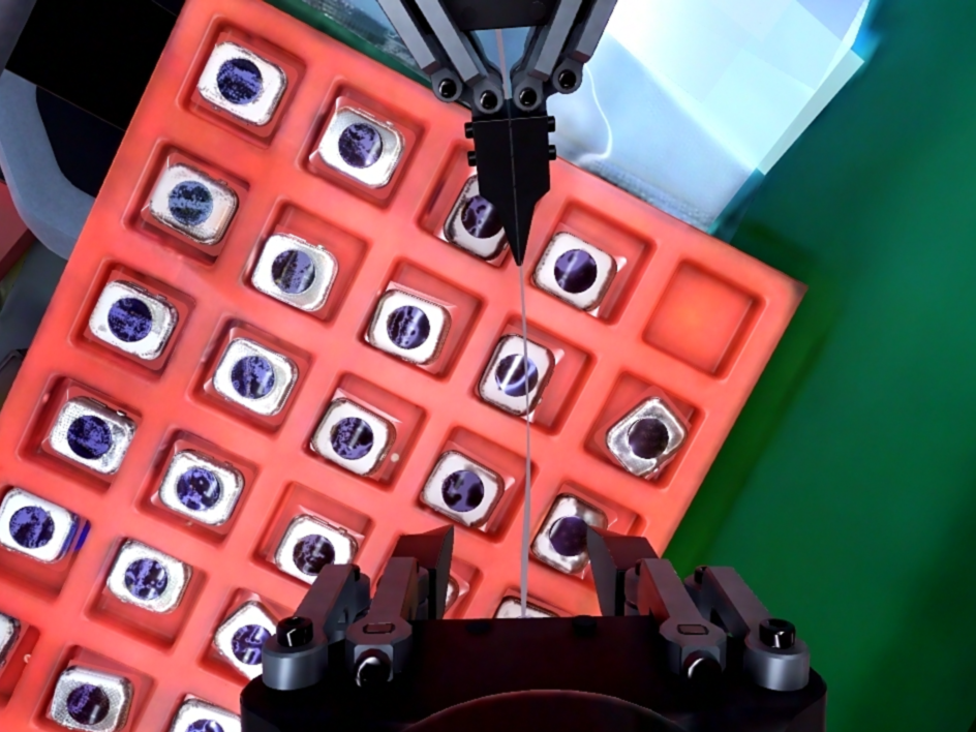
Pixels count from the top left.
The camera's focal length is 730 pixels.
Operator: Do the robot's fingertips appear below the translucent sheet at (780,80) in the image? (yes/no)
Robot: yes
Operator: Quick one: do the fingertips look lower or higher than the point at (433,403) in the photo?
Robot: lower
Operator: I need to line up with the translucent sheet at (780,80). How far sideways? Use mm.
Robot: right 165
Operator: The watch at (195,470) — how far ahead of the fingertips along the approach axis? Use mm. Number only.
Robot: 208
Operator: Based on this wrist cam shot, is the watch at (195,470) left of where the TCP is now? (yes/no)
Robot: yes
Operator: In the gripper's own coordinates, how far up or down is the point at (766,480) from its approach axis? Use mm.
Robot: down 39
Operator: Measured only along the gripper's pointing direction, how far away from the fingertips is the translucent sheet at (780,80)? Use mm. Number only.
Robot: 231
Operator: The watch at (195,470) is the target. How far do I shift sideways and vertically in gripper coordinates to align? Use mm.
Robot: left 191 and down 25
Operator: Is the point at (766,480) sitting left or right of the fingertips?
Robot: right
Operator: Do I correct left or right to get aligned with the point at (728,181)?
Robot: right
